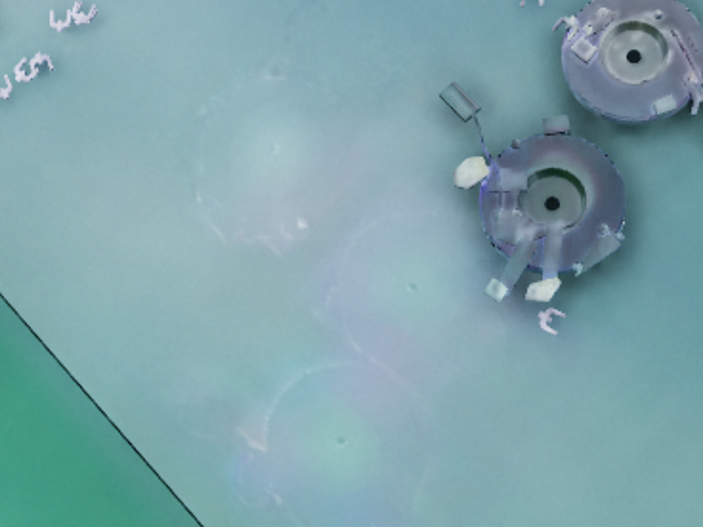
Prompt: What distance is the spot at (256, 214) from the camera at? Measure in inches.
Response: It's about 19.9 in away.

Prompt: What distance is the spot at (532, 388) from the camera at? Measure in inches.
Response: The spot at (532, 388) sits about 19.0 in away.

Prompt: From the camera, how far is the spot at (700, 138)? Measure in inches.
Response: The depth is 19.5 in.

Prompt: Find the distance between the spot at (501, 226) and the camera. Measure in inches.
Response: 19.2 in or so.

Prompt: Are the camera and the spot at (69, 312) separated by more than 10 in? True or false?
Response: True

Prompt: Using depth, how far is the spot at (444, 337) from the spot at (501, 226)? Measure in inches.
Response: Best guess: 1.4 in.

